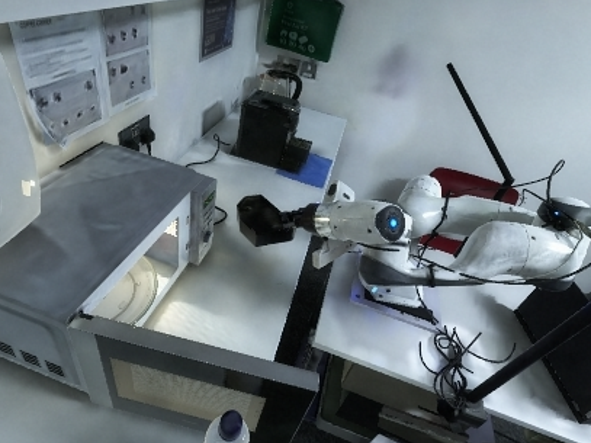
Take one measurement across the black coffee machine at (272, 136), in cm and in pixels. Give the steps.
Physical span ≈ 27.8 cm
Edge pixels: (265, 165), (284, 97)
Span in pixels = √((284 − 265)² + (165 − 97)²) = 71 px
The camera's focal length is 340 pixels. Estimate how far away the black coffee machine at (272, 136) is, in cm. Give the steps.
Depth = focal length × physical span / span in pixels = 340 × 27.8 / 71 = 133.1 cm
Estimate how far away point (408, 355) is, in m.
1.000
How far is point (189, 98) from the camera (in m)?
1.248
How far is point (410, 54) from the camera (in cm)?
171.2
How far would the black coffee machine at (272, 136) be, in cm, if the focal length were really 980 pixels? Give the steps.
Depth = focal length × physical span / span in pixels = 980 × 27.8 / 71 = 383.7 cm
